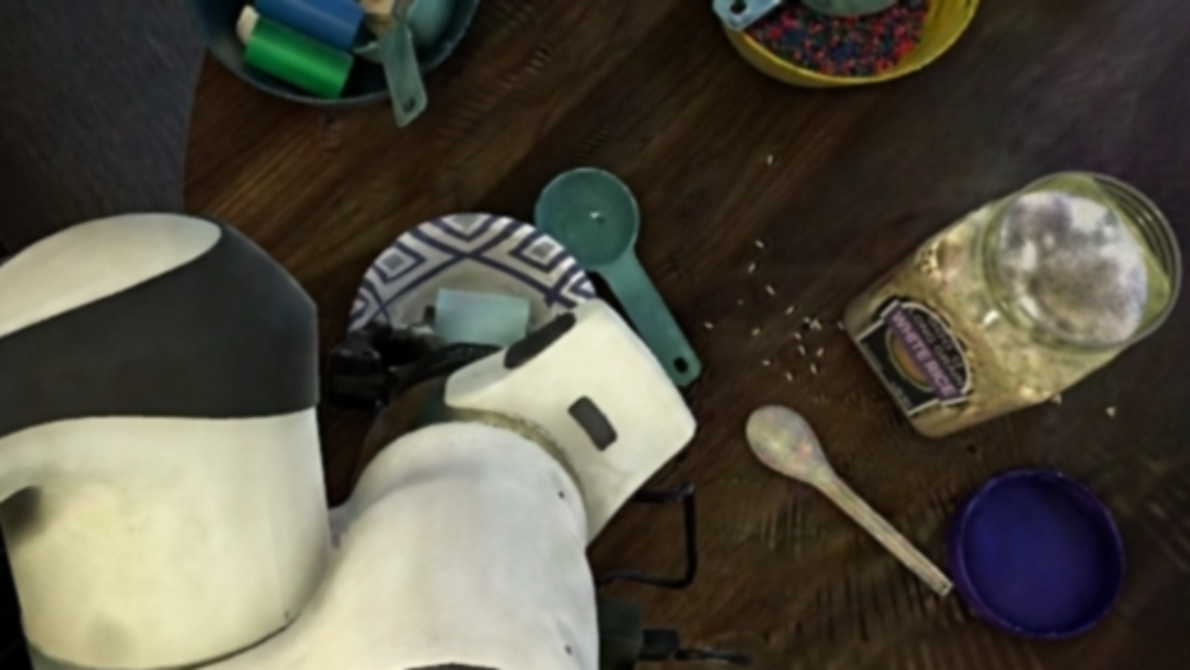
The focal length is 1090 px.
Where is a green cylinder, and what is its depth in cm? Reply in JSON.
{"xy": [277, 53], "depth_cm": 63.6}
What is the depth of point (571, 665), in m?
0.29
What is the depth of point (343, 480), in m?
0.64
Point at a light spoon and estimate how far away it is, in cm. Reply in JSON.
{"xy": [766, 431], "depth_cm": 64.8}
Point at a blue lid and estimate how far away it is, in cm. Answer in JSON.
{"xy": [1043, 534], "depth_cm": 64.8}
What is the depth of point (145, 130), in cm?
138.0
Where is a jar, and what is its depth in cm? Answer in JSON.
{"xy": [998, 337], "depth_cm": 54.2}
